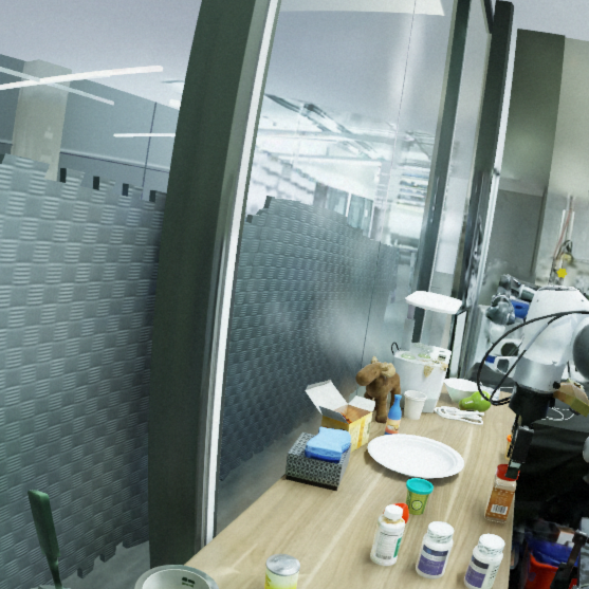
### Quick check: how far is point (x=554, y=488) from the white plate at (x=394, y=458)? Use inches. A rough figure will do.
Approximately 39 inches.

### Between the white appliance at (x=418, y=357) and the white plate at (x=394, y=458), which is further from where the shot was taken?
The white appliance.

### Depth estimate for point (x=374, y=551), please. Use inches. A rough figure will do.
Approximately 28 inches.

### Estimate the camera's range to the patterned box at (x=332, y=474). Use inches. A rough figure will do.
Approximately 37 inches.

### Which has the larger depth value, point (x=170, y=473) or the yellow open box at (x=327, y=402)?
The yellow open box at (x=327, y=402).

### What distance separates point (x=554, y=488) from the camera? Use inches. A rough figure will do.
Approximately 65 inches.

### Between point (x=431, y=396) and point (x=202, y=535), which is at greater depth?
Point (x=431, y=396).

